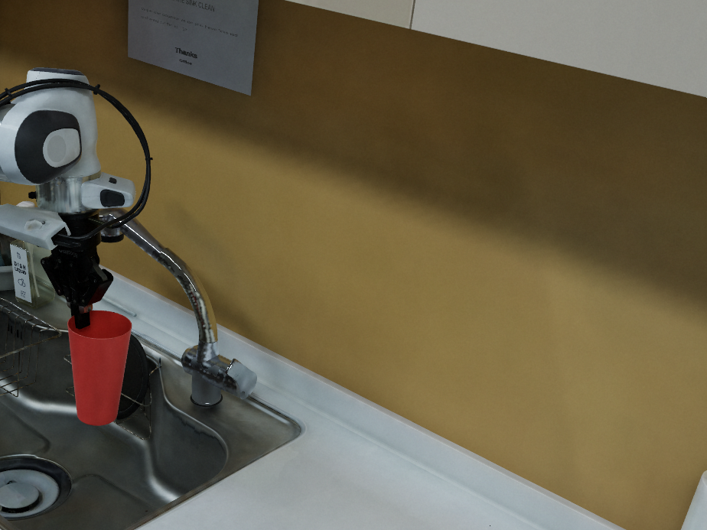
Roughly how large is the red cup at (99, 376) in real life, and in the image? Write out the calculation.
Real size ≈ 16.9 cm
Edge pixels: (99, 310), (99, 425)
Size in the image = 425 − 310 = 115 px
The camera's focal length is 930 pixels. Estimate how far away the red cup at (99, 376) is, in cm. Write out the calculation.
Distance from the camera = focal length × real size ÷ size in the image = 930 × 16.9 ÷ 115 = 136.7 cm
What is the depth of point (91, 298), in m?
1.282
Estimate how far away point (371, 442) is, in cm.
149.9
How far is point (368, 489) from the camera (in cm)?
138.3
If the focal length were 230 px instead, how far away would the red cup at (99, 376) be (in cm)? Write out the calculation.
Distance from the camera = focal length × real size ÷ size in the image = 230 × 16.9 ÷ 115 = 33.8 cm
